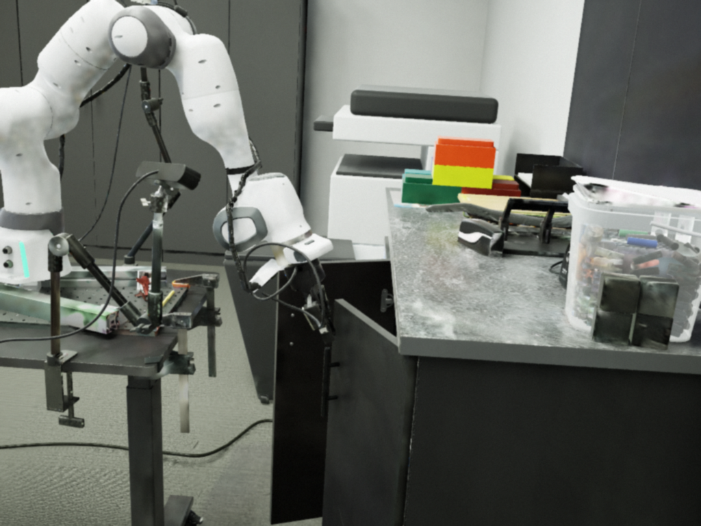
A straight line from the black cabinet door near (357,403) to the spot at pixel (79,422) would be 0.5m long.
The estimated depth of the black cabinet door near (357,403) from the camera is 1.5m.
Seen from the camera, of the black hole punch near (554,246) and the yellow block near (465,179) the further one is the yellow block.
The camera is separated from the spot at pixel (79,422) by 1.4m.
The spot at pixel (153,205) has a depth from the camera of 1.2m.
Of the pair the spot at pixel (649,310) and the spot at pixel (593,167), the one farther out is the spot at pixel (593,167).
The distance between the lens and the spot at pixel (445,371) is 1.3m.
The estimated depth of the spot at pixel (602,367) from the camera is 1.3m.
